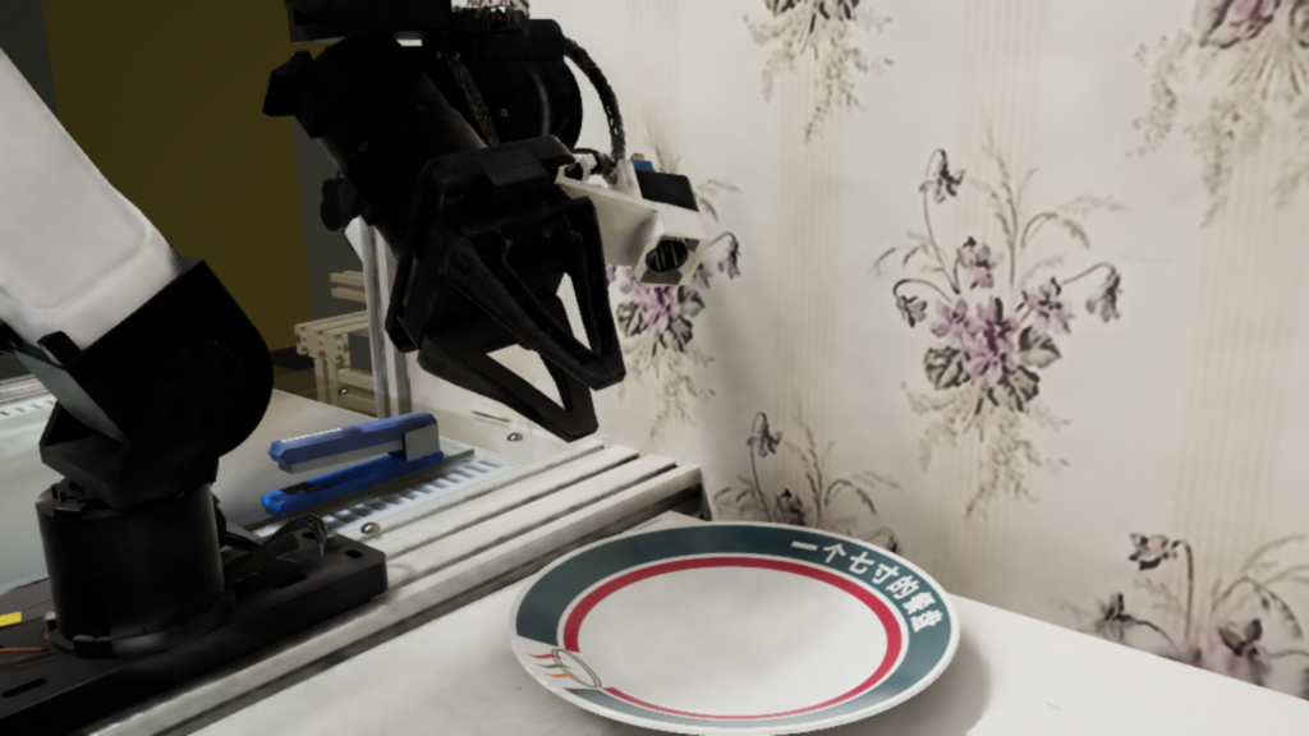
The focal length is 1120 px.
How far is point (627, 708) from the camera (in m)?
0.40
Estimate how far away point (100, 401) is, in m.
0.41
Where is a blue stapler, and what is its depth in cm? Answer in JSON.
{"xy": [413, 435], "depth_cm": 66.5}
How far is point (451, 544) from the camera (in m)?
0.58
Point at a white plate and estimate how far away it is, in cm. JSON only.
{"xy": [650, 606], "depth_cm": 49.5}
